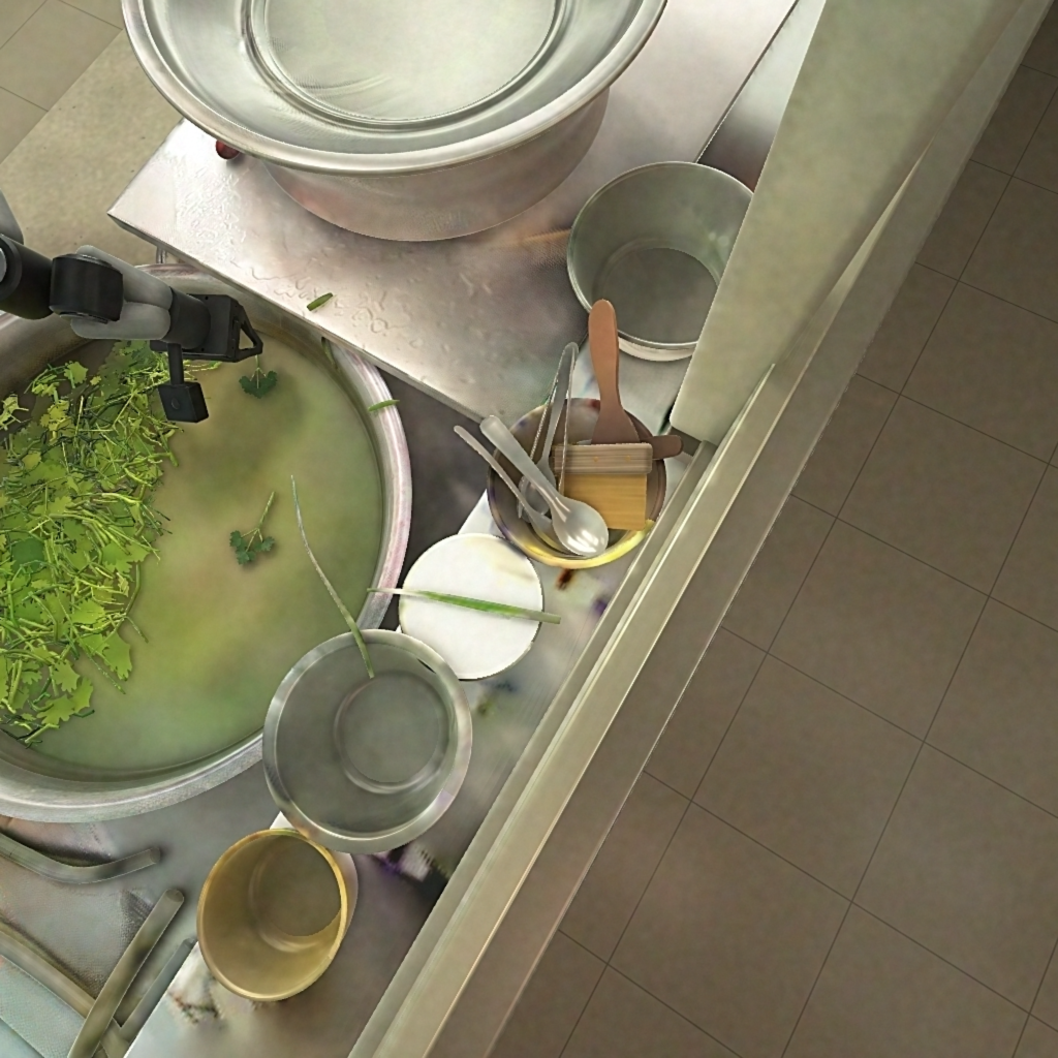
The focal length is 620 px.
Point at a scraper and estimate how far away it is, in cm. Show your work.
Pixel: (624, 503)
Edge pixels: (603, 520), (610, 444)
Span in the image = √((610 - 603)² + (520 - 444)²) = 76 px
Actual span ≈ 7.3 cm
Distance from the camera = focal length × actual span / span in the image = 620 × 7.3 / 76 = 59.6 cm
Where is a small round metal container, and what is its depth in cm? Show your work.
Pixel: (243, 926)
Edge pixels: (205, 882), (338, 946)
Span in the image = √((338 - 205)² + (946 - 882)²) = 148 px
Actual span ≈ 12.7 cm
Distance from the camera = focal length × actual span / span in the image = 620 × 12.7 / 148 = 53.2 cm
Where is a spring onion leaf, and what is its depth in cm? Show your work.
Pixel: (521, 612)
Edge pixels: (379, 587), (560, 619)
Span in the image = √((560 - 379)² + (619 - 587)²) = 184 px
Actual span ≈ 17.5 cm
Distance from the camera = focal length × actual span / span in the image = 620 × 17.5 / 184 = 59.0 cm
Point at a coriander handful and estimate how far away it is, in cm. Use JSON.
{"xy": [25, 550], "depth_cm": 76.1}
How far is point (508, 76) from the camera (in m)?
0.622
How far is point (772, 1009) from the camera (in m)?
1.354
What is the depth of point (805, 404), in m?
0.587
